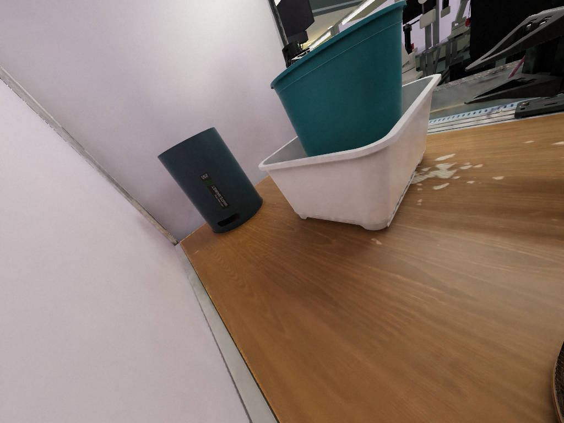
closest to cam between pixel (507, 84) and pixel (380, 307)?
pixel (380, 307)
What distance separates the white plastic tub at (380, 178) from pixel (463, 221) in inches?
5.8
Give me the range from the camera to the white plastic tub at (380, 178). Give it in inches.
9.8
What's the camera's distance to pixel (391, 48) in inches?
10.3
the camera and pixel (261, 329) less than 6in apart?
No.
